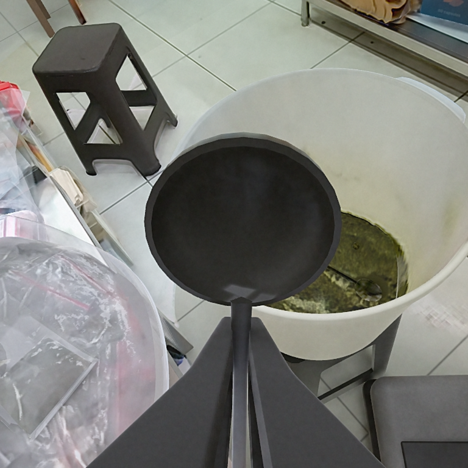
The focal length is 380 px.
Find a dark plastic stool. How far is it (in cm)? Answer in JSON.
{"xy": [101, 56], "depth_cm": 128.5}
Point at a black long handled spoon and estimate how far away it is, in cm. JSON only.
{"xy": [258, 233], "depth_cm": 8.8}
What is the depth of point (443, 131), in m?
0.430
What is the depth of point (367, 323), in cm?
37.9
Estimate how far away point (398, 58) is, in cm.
172.0
